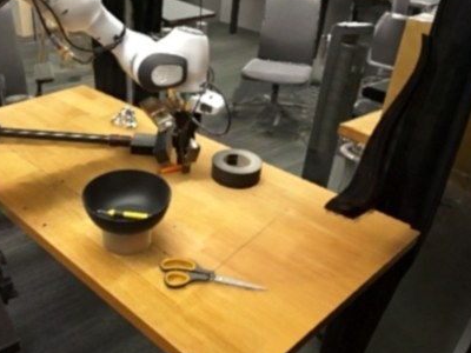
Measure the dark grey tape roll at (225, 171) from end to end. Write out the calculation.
True span ≈ 12.2 cm
Edge pixels: (211, 169), (261, 169)
Span in pixels = 261 - 211 = 50 px
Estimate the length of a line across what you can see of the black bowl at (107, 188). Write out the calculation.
True span ≈ 16.6 cm
Edge pixels: (82, 202), (169, 202)
Span in pixels = 169 - 82 = 87 px
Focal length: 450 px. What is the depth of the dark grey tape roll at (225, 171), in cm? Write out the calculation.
Depth = focal length × true span / span in pixels = 450 × 12.2 / 50 = 109.8 cm
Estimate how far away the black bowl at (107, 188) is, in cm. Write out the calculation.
Depth = focal length × true span / span in pixels = 450 × 16.6 / 87 = 85.9 cm
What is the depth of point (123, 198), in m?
0.926
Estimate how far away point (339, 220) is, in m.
0.994
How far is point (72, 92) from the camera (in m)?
1.609
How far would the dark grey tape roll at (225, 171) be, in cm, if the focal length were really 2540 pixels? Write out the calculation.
Depth = focal length × true span / span in pixels = 2540 × 12.2 / 50 = 619.8 cm
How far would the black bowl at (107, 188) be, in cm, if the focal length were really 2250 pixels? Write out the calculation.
Depth = focal length × true span / span in pixels = 2250 × 16.6 / 87 = 429.3 cm
